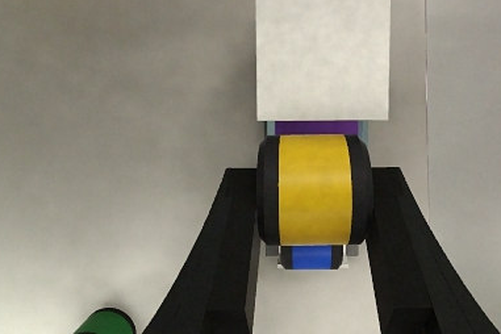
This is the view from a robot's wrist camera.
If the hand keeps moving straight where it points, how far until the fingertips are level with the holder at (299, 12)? roughly 3.0 cm
